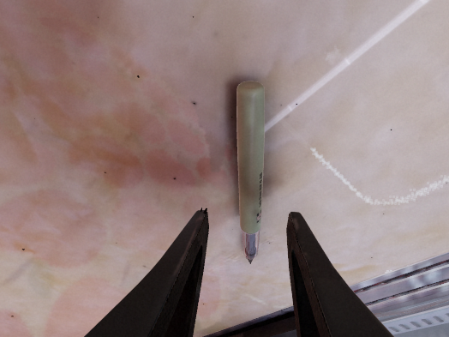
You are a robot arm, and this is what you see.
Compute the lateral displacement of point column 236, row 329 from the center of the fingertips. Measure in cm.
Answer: left: 1.4 cm
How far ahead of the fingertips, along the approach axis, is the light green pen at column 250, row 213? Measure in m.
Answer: 0.008 m
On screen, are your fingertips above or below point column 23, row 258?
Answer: above
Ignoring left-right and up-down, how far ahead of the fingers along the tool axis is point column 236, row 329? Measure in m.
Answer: 0.025 m
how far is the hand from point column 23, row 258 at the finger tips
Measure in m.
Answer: 0.182 m
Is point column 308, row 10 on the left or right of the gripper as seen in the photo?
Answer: right
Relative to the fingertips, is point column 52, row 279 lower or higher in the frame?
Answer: lower
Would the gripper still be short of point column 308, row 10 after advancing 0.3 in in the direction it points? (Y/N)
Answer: Y
